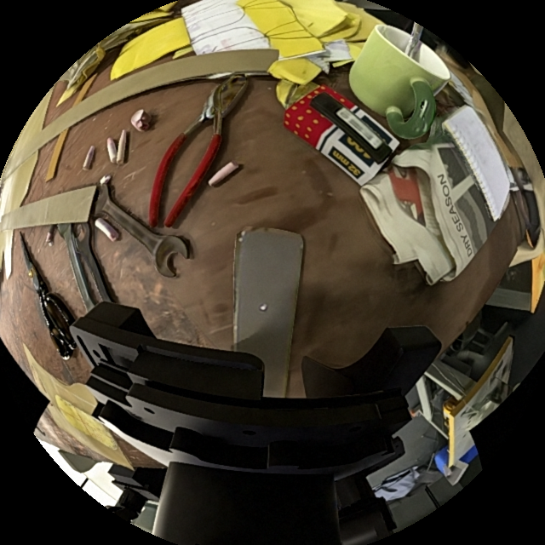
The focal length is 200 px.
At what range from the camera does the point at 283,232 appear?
0.15 m

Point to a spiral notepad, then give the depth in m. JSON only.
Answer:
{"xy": [472, 170], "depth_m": 0.128}

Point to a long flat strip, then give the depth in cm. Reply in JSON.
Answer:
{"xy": [192, 64], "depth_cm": 12.4}

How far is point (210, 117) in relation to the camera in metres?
0.14

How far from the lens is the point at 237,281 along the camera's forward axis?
0.508 feet

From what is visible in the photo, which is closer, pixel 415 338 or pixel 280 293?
pixel 415 338

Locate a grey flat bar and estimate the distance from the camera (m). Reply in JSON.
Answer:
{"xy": [261, 268], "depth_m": 0.155}

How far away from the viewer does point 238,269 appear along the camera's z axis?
0.15m

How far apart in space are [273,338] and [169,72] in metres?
0.32

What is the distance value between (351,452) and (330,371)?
6.1 centimetres

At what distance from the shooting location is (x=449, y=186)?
131 millimetres

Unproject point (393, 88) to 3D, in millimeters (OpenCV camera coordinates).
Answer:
(113, -172, 102)

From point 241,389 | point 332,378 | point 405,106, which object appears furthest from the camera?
point 405,106

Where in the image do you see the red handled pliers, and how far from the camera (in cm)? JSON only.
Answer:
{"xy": [225, 99], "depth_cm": 13.3}

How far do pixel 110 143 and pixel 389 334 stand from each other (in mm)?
278

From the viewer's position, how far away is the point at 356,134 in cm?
11.8

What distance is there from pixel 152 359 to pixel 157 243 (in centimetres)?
13.8

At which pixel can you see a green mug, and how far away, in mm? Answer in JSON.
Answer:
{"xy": [398, 97], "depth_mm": 110}

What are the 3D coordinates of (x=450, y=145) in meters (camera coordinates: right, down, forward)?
(0.225, -0.161, 0.141)

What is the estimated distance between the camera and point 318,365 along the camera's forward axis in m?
0.11

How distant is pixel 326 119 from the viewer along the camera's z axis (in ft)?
0.41
